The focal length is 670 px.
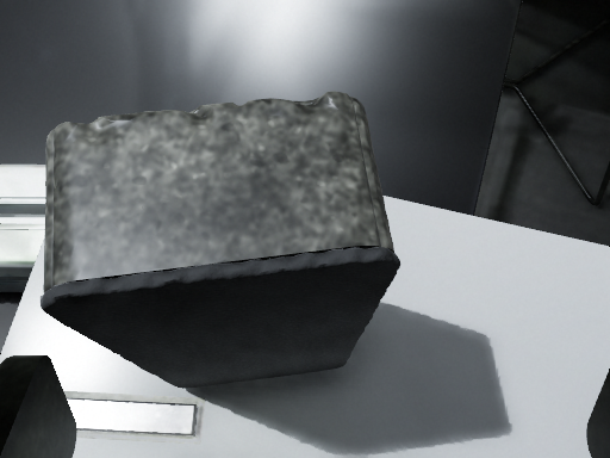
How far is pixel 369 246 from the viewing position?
9.4 centimetres

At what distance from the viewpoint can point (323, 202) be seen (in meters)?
0.095

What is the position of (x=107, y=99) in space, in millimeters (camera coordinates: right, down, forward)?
(-91, -60, 311)

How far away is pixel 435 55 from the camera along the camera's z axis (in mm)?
313

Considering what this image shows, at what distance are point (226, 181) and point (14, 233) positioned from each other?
16.7 centimetres

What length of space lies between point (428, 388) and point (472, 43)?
0.576ft

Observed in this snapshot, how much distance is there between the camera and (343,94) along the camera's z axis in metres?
0.102

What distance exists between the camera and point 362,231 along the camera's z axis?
0.094 meters

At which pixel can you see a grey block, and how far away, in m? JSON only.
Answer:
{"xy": [128, 268], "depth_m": 0.091}

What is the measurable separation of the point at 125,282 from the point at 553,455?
16.5 centimetres

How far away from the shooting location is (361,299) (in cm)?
11.6

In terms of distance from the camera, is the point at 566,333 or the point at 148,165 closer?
the point at 148,165

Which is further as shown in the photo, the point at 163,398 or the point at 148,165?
the point at 163,398

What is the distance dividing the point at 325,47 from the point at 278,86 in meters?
0.030

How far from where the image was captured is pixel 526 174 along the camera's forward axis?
4.241ft

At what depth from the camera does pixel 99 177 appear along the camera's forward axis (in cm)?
9.6

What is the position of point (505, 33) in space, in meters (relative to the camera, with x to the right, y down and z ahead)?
(0.094, -0.091, 0.316)
